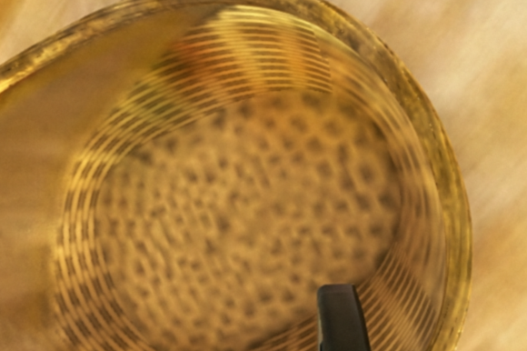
would 7 centimetres of forward travel leave the gripper short of pixel column 67, row 35
(Y/N)
Answer: Y
If we only count the gripper's forward direction, how far is pixel column 502, row 160 from the fingertips? Reply in plain English.
Answer: About 13.9 centimetres.
In the gripper's frame, what is the left/right and up/down move toward pixel column 67, row 35? Reply in plain English.
Answer: 10.5 centimetres left and 4.1 centimetres up.
What lateral offset do the fingertips have to make up to be aligned with pixel column 502, row 160? Reply in plain English.
Answer: Looks like 3.7 centimetres right.
